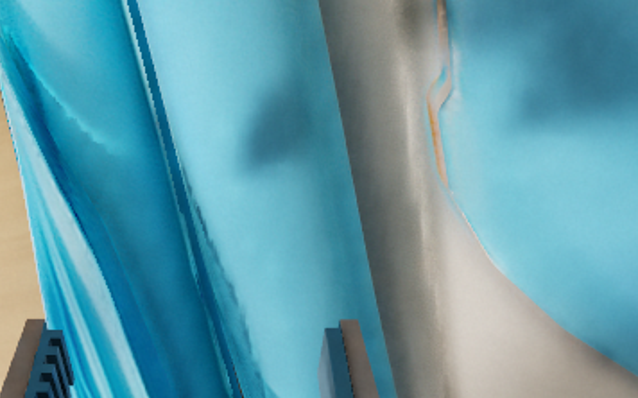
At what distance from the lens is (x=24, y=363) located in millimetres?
107

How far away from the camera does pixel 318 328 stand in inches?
6.83

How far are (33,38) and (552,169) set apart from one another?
14.4cm

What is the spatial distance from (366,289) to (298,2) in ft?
0.265

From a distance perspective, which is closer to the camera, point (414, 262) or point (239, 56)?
point (239, 56)

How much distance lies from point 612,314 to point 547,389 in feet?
0.112

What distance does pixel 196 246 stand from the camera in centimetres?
18.3

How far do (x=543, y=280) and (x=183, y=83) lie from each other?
11.8 centimetres

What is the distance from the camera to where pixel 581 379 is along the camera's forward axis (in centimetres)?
21.1

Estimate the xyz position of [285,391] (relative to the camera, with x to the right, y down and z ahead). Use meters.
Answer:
(-0.010, 0.055, 0.179)

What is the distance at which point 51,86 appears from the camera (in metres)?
0.158

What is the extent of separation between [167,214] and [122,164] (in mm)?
19

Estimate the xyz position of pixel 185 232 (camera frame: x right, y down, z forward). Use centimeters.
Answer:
(-4.0, 1.0, 17.8)

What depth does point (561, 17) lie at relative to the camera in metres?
0.172

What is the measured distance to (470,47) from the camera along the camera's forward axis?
180mm

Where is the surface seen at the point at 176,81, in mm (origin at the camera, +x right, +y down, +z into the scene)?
(-38, -31, 161)

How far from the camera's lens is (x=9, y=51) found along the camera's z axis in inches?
6.36

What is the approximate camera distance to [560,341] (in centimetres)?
20.8

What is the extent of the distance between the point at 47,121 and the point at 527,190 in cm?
13.4
